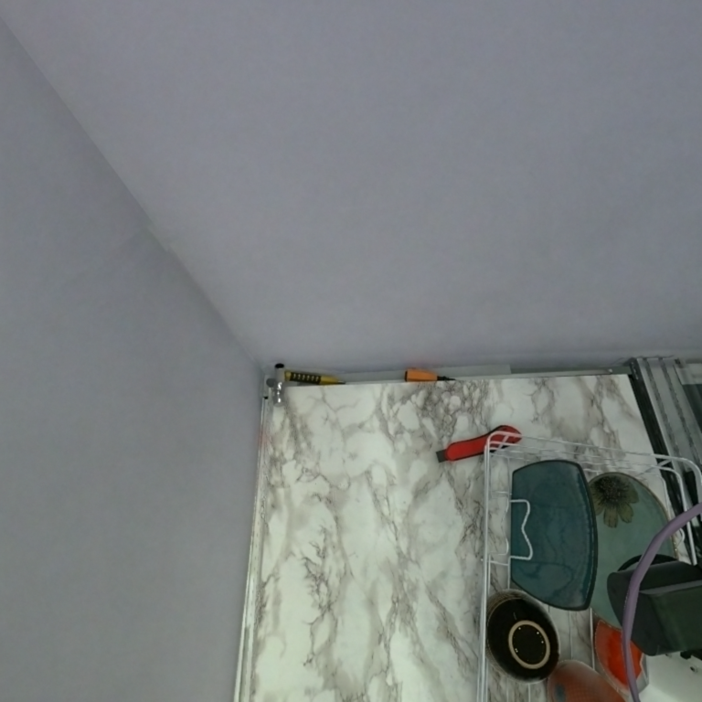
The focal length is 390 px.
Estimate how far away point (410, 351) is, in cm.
76.7
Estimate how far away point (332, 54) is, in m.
0.29
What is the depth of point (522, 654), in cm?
53.0
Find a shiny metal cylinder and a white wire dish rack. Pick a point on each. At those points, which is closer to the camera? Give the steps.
Shiny metal cylinder: at (277, 403), depth ~ 77.0 cm
White wire dish rack: at (484, 677), depth ~ 57.1 cm
Depths: 57.1 < 77.0
Closer: white wire dish rack
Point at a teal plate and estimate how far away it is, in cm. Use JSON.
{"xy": [553, 488], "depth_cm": 58.4}
